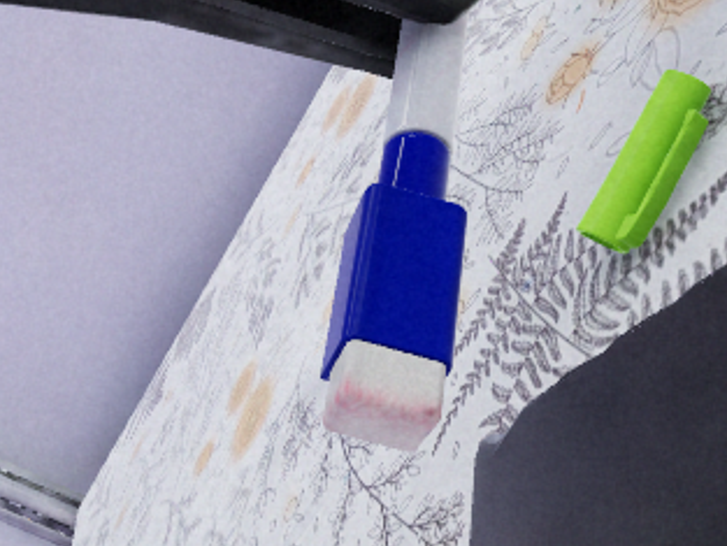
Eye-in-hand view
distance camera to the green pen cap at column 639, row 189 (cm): 24
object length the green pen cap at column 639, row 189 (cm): 4
